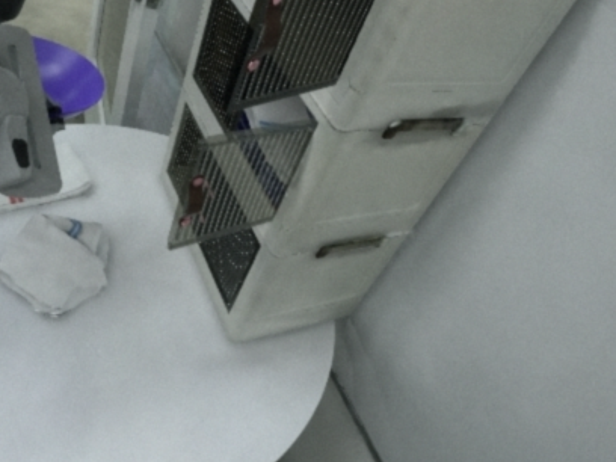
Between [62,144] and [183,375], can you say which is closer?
[183,375]

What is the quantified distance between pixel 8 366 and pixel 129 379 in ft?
0.647

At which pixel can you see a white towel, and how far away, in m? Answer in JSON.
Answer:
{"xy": [67, 277], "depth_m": 1.030}

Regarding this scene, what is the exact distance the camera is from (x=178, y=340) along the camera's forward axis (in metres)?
1.055

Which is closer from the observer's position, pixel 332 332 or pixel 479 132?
pixel 479 132

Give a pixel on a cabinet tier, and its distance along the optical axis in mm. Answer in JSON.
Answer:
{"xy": [369, 195], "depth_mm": 902}

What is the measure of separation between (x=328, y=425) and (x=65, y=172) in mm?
859

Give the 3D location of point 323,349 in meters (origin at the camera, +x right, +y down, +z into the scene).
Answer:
(0.028, 0.237, 1.168)

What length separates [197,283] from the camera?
1.156 meters

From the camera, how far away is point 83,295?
1.036 metres

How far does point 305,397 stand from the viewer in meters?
1.080

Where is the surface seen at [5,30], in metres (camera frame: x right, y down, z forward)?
(-0.337, -0.222, 0.586)

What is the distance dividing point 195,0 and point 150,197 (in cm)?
84.2

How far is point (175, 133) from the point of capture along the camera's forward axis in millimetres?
1198

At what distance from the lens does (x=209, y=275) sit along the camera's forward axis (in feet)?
3.728

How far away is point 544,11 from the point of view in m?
0.742

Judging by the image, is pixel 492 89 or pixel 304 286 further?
pixel 304 286

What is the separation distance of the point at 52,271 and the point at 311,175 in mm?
550

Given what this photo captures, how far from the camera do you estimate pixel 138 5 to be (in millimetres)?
1408
